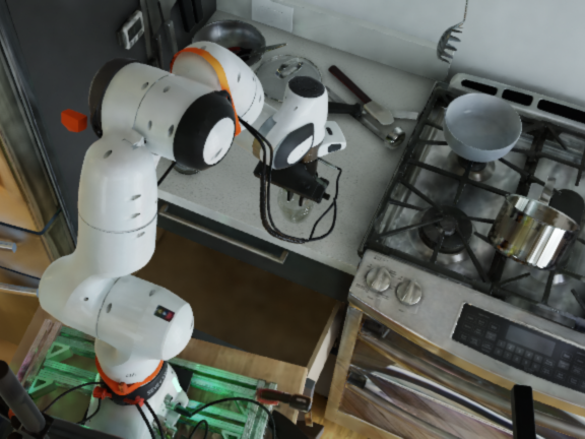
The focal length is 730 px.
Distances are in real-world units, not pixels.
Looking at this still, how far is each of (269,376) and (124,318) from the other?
48.4cm

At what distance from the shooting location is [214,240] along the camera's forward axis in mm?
1820

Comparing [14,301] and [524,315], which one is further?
[14,301]

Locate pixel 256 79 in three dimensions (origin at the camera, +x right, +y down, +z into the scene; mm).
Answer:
(-56, -215, 1126)

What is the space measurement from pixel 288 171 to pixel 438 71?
2.205 ft

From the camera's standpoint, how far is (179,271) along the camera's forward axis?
7.051 ft

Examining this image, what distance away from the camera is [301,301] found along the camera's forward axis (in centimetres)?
211.2

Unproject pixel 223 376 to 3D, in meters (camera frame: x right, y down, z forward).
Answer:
(-0.135, 0.309, 1.437)

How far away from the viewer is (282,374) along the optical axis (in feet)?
4.88

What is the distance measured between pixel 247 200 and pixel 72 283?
687 millimetres

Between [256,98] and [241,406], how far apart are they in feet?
2.03

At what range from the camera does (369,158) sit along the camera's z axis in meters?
1.79

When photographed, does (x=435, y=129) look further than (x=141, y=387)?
Yes

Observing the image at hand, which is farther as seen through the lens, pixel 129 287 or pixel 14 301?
pixel 14 301

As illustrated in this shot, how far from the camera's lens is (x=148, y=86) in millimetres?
966

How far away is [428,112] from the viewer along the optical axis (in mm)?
1821

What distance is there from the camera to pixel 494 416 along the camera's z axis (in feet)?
5.89
